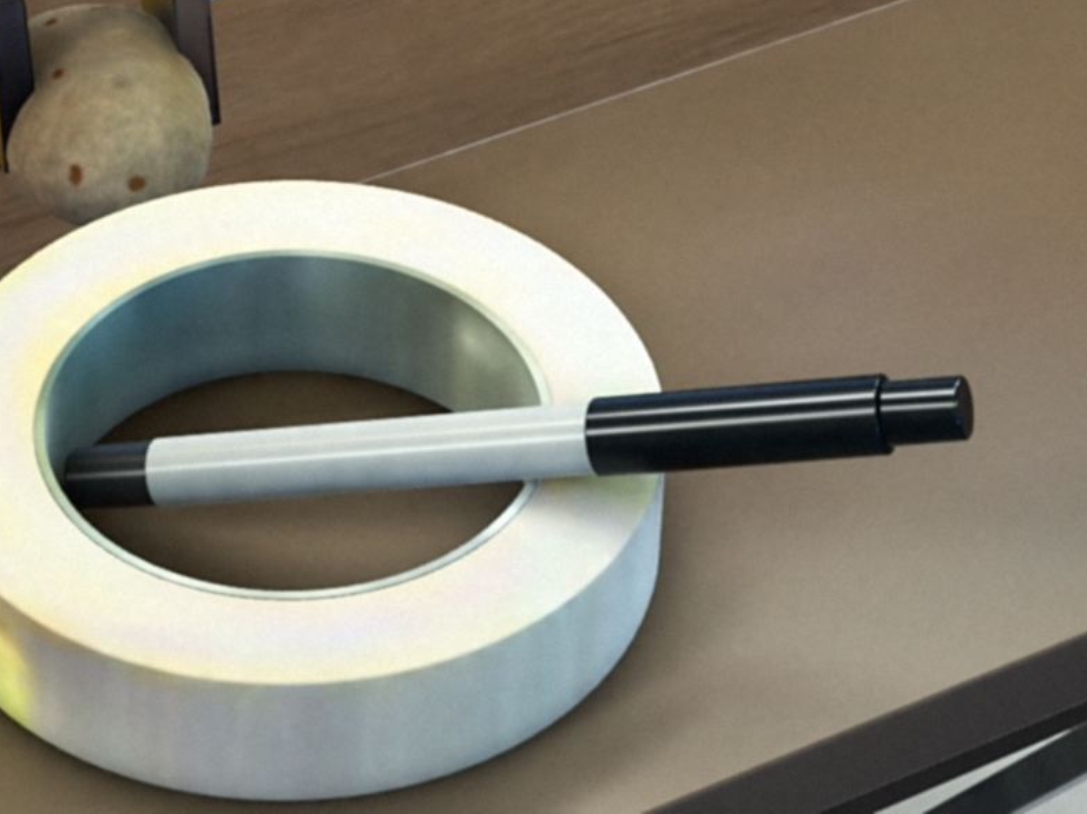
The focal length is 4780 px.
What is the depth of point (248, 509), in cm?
74.3
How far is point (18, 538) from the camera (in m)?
0.70
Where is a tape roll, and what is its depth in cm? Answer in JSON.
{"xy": [190, 655], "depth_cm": 68.3}
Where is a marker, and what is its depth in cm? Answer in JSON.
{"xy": [108, 481], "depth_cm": 72.8}
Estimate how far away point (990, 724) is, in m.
0.73
